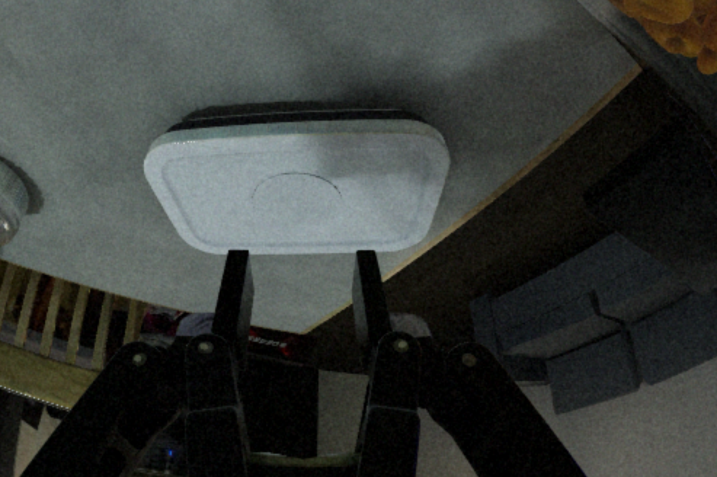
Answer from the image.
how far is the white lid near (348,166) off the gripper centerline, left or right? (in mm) right: 22 millimeters
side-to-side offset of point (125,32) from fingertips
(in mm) left: 86 millimeters
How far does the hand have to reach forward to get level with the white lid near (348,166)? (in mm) around 63 millimeters
